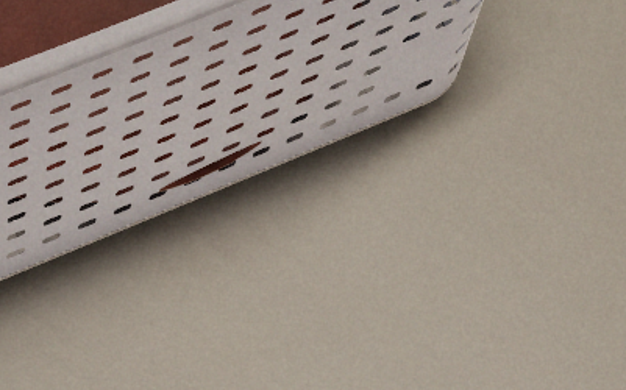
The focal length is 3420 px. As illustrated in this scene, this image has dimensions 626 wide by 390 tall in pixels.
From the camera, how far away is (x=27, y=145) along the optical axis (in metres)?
0.748

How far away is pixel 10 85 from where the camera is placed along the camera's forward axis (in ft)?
2.345

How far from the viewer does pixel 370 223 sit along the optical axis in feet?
2.669

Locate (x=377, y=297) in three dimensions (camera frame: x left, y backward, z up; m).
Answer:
(-0.015, -0.801, -0.024)

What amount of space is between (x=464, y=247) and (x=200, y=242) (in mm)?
63

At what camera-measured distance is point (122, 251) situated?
2.633 ft

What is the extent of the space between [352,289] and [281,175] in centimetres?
3.6

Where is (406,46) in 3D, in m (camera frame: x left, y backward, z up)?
(-0.022, -0.804, 0.035)

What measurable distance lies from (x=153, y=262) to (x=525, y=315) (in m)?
0.088

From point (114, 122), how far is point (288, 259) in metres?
0.067

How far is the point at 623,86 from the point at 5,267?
164 mm

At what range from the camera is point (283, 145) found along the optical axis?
811 mm

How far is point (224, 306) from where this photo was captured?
796mm

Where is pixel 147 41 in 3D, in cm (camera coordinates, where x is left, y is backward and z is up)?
(3.6, -73.7, 3.3)

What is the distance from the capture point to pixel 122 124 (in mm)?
762

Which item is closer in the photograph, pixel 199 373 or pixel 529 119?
pixel 199 373

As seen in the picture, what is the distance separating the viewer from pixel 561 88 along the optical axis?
0.842m

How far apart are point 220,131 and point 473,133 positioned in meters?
0.074

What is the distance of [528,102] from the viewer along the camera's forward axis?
2.753 ft

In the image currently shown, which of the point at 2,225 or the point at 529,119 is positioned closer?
the point at 2,225
